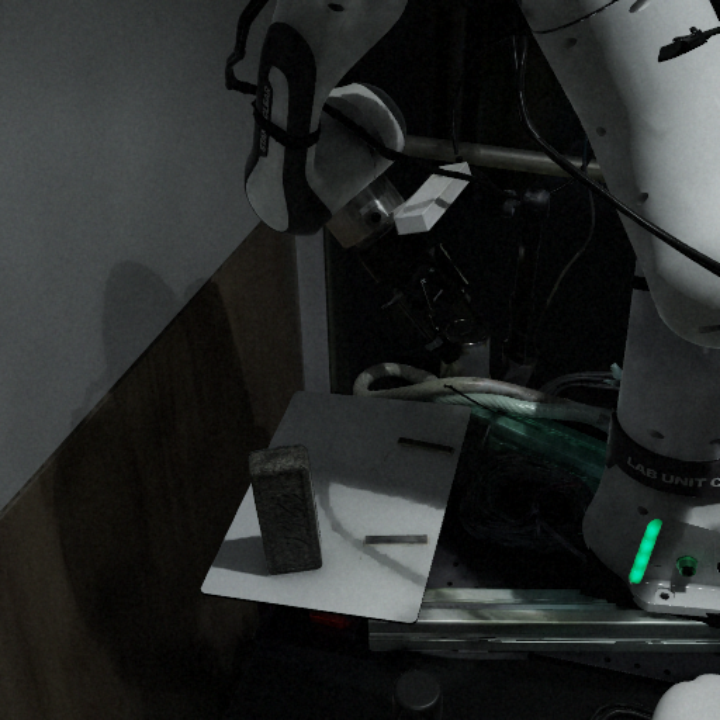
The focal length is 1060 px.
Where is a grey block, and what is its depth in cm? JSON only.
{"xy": [281, 549], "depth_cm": 94.8}
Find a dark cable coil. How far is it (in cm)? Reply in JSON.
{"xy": [485, 512], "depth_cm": 106.4}
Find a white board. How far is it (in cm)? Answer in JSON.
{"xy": [398, 470], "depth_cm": 106.8}
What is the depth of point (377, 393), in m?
1.199
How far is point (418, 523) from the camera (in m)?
1.005
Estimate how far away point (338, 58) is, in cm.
90.4
